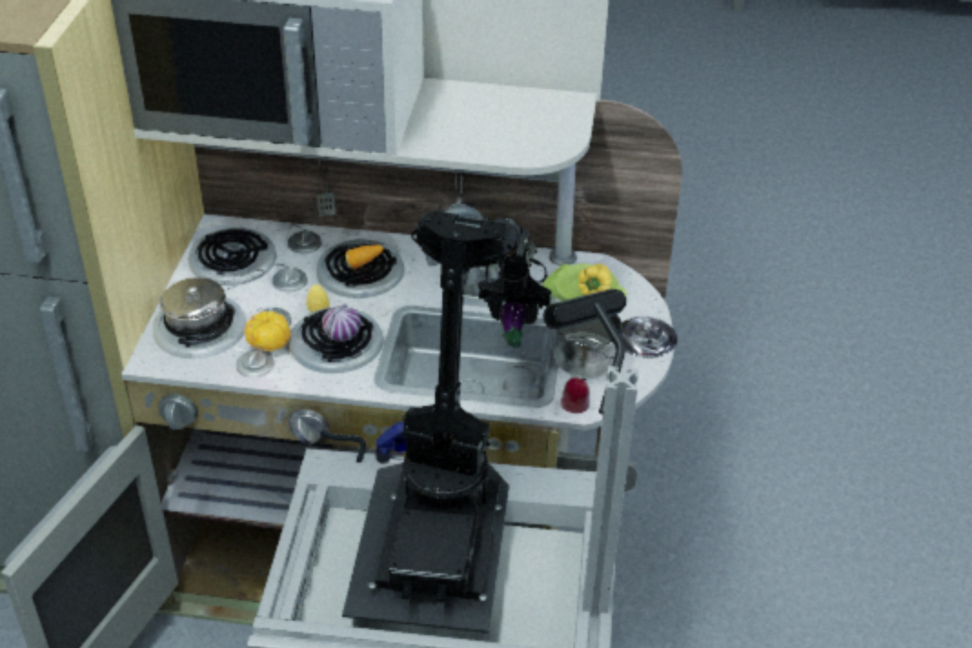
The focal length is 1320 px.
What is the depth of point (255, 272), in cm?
201.2
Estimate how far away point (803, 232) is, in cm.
304.0
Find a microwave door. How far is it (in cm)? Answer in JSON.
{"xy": [182, 42], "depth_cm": 169.7}
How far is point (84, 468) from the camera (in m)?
2.01
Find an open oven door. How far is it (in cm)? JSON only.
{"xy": [104, 574], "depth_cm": 195.2}
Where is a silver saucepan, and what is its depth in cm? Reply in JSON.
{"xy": [184, 324], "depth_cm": 187.5}
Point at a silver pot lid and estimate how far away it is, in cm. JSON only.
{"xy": [637, 341], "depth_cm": 191.2}
